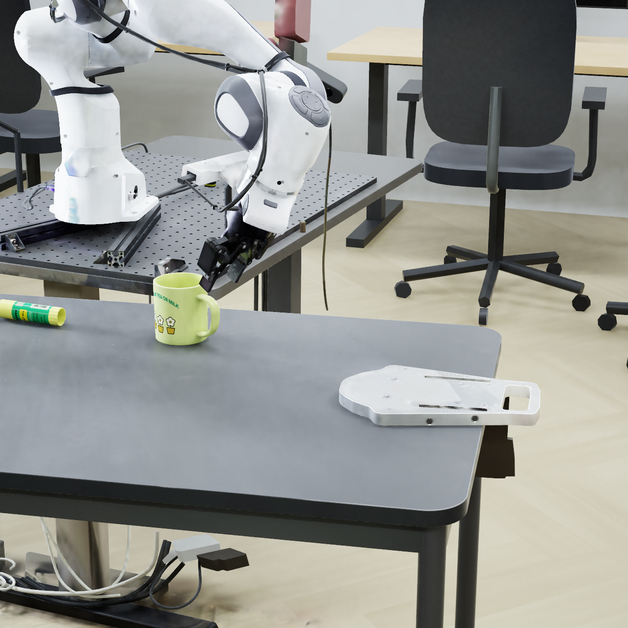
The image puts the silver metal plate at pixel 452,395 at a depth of 2.07 metres.
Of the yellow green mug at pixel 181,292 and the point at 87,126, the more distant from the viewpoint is the point at 87,126.
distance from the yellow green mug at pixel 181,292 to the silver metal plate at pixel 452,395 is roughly 0.48 metres
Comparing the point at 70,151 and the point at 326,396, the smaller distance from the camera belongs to the point at 326,396.
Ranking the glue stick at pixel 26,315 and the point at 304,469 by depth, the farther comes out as the glue stick at pixel 26,315.
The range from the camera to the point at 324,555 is 3.19 metres.
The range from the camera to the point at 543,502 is 3.45 metres.
